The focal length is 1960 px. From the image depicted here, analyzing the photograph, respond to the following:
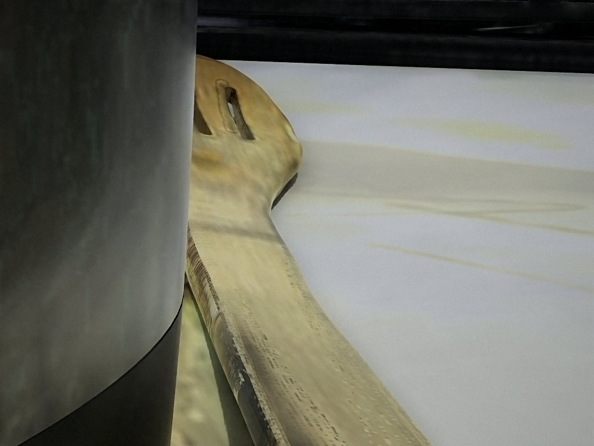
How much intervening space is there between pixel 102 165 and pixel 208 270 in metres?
0.146

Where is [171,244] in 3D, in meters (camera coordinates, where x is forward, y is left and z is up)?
(0.277, 0.018, -0.003)

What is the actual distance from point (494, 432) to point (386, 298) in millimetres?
72

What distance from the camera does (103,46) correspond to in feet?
0.805

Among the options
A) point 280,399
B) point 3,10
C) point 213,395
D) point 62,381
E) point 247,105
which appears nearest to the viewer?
point 3,10

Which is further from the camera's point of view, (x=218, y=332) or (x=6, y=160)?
(x=218, y=332)

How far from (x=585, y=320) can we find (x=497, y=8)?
23.1 centimetres

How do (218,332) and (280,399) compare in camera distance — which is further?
(218,332)

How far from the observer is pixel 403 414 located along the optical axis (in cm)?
32.9

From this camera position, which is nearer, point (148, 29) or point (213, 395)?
point (148, 29)

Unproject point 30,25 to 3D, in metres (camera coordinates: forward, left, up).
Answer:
(0.231, 0.031, 0.023)

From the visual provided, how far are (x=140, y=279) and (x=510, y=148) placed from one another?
265 millimetres

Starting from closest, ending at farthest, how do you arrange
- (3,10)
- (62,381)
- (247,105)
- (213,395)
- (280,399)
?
(3,10), (62,381), (280,399), (213,395), (247,105)

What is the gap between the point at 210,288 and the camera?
0.385 meters

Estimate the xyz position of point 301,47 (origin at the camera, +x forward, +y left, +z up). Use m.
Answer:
(0.627, -0.001, 0.056)

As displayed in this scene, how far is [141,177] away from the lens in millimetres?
260

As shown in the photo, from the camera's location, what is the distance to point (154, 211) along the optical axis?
10.50 inches

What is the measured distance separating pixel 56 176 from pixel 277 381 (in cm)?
10.0

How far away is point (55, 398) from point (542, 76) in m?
0.363

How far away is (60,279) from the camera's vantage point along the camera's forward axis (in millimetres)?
245

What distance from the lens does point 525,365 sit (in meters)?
0.374

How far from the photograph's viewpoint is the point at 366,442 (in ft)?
1.009

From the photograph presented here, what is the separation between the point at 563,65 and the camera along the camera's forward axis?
1.960 feet
